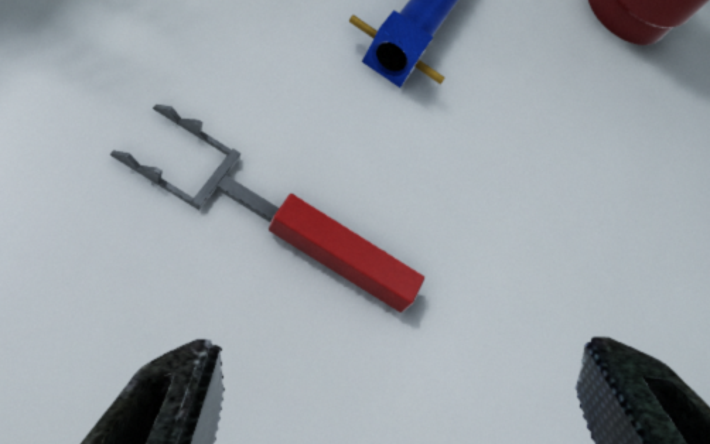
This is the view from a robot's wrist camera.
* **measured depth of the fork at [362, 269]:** 0.32 metres
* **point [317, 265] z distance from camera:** 0.34 metres
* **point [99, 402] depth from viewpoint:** 0.28 metres
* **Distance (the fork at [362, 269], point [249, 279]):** 0.05 metres
